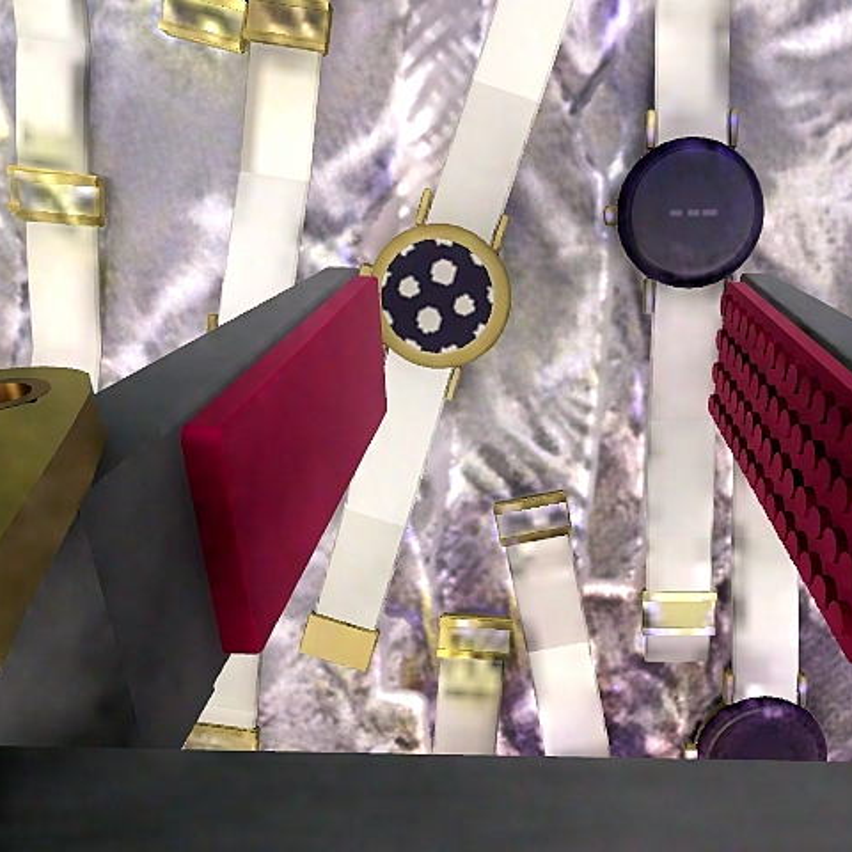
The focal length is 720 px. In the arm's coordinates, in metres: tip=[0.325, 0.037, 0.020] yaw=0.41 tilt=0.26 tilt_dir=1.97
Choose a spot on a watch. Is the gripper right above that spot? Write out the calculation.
Watch: at (710, 194)
Going straight down, the gripper lands at: (543, 334)
Error right in the image ~ 0.039 m
Error up in the image ~ 0.034 m
Image right, in the arm's axes = (cos(yaw), sin(yaw)) = (cos(0.41), sin(0.41)) = (0.917, 0.399)
Image up, in the arm's axes = (-sin(yaw), cos(yaw)) = (-0.399, 0.917)
Move = error right * image right + error up * image up = 0.039 * (0.917, 0.399) + 0.034 * (-0.399, 0.917) = (0.022, 0.047) m
Goal = tip + move = (0.325, 0.037) + (0.022, 0.047) = (0.347, 0.084) m
Length of the move = sqrt(0.022**2 + 0.047**2) = 0.052 m
Lined up (within 0.02 m)? 0.052 >= 0.02, so no
